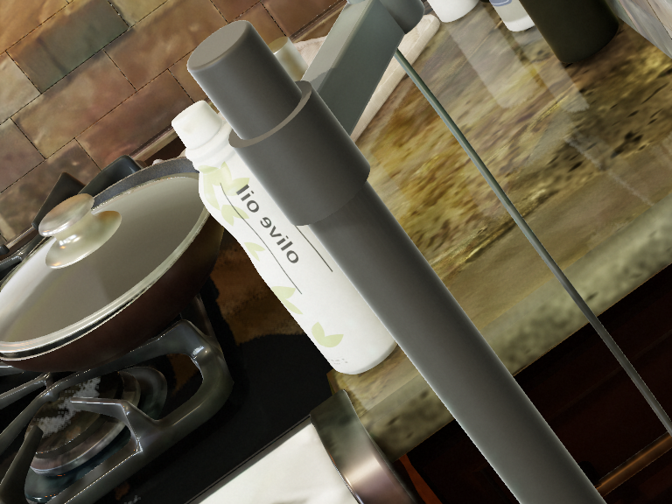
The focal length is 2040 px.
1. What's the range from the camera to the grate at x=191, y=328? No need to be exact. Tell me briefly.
About 1.4 m from the camera.
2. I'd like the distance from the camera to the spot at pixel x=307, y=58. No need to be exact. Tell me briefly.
Roughly 1.7 m.
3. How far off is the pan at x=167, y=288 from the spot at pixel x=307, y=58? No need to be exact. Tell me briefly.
Somewhere around 0.4 m.
